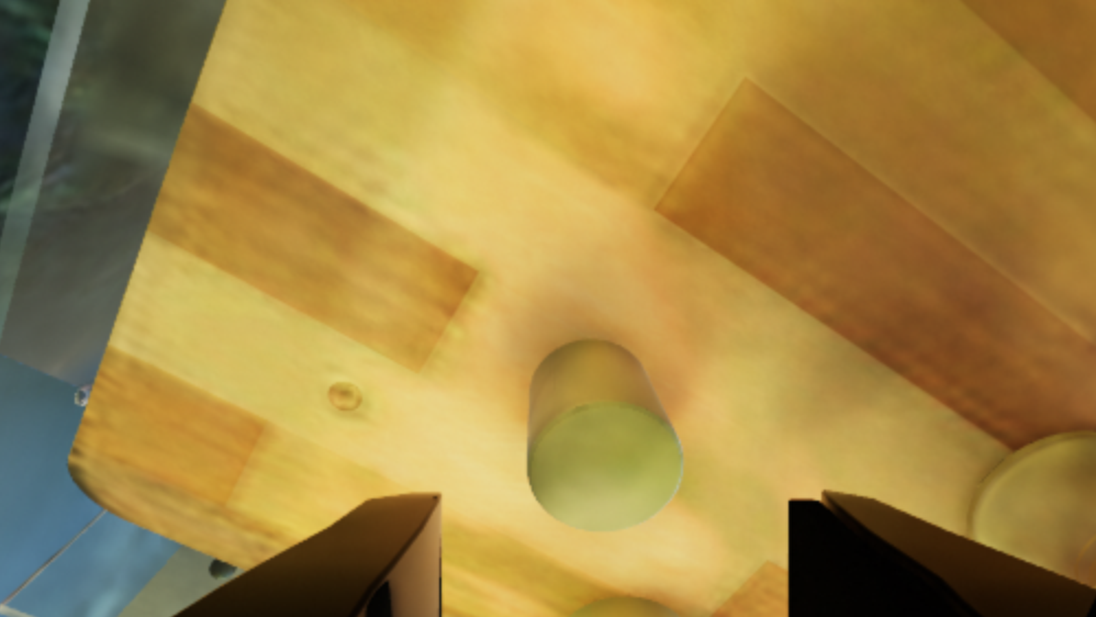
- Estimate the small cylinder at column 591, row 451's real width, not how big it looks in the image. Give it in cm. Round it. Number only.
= 3
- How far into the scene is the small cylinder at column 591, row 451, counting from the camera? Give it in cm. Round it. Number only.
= 8
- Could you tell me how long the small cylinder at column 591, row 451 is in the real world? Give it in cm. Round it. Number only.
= 4
